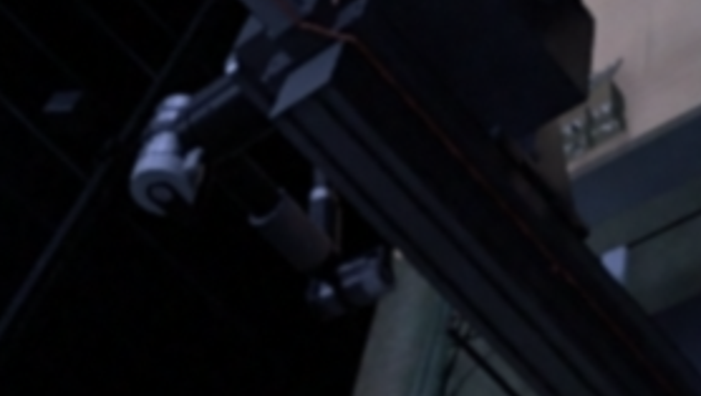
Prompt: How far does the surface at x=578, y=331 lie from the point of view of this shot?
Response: Approximately 1.31 m.

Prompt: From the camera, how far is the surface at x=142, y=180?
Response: Approximately 1.54 m.

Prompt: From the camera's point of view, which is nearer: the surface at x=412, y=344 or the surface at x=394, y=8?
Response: The surface at x=394, y=8.

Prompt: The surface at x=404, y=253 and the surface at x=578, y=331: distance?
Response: Approximately 0.22 m.

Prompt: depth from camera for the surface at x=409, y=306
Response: Approximately 3.28 m.

